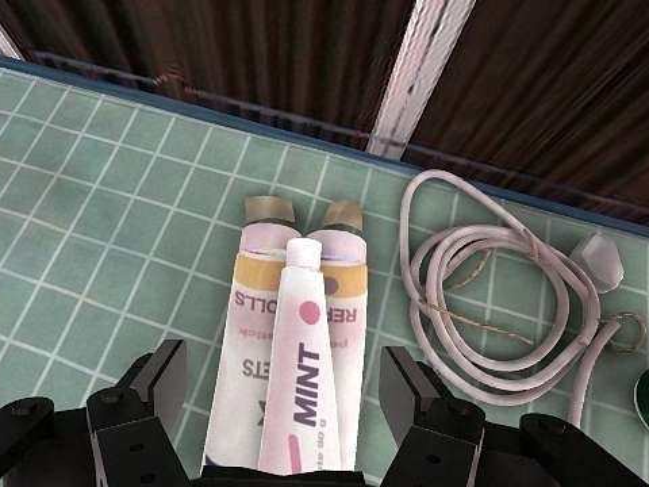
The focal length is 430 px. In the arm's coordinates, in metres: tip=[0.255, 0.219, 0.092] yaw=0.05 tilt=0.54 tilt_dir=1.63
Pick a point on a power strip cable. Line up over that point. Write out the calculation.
Power strip cable: pixel (575, 413)
Spot straight below the gripper: (281, 389)
Offset right in the picture ~ 0.200 m
Offset up in the picture ~ -0.006 m
Picture right, in the arm's axes = (cos(yaw), sin(yaw)) = (cos(0.05), sin(0.05)) = (0.999, 0.050)
Picture up, in the arm's axes = (-sin(yaw), cos(yaw)) = (-0.050, 0.999)
Move = offset right * picture right + offset up * picture up = 0.200 * (0.999, 0.050) + (-0.006) * (-0.050, 0.999) = (0.200, 0.004) m
New position = tip + move = (0.255, 0.219) + (0.200, 0.004) = (0.455, 0.223) m
Length of the move = sqrt(0.200**2 + 0.004**2) = 0.200 m
Already lined up (within 0.02 m)? 0.200 >= 0.02, so no
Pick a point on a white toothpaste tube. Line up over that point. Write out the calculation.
White toothpaste tube: pixel (310, 438)
Spot straight below the gripper: (281, 389)
Offset right in the picture ~ 0.017 m
Offset up in the picture ~ -0.026 m
Picture right, in the arm's axes = (cos(yaw), sin(yaw)) = (cos(0.05), sin(0.05)) = (0.999, 0.050)
Picture up, in the arm's axes = (-sin(yaw), cos(yaw)) = (-0.050, 0.999)
Move = offset right * picture right + offset up * picture up = 0.017 * (0.999, 0.050) + (-0.026) * (-0.050, 0.999) = (0.018, -0.025) m
New position = tip + move = (0.255, 0.219) + (0.018, -0.025) = (0.273, 0.194) m
Length of the move = sqrt(0.018**2 + (-0.025)**2) = 0.031 m
Already lined up (within 0.02 m)? 0.031 >= 0.02, so no
